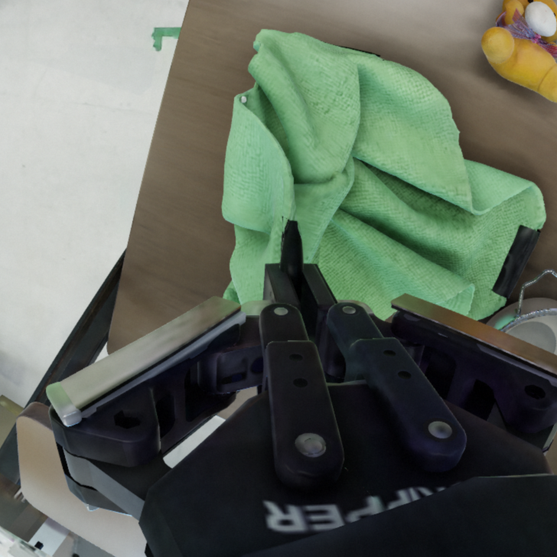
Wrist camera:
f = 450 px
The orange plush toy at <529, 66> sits 7.6 inches from the camera.
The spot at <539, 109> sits 8.9 inches from the camera.
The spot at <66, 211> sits 45.9 inches from the camera.
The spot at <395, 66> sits 8.6 inches from the camera.
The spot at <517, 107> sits 9.0 inches from the camera.
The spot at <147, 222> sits 12.4 inches from the camera.
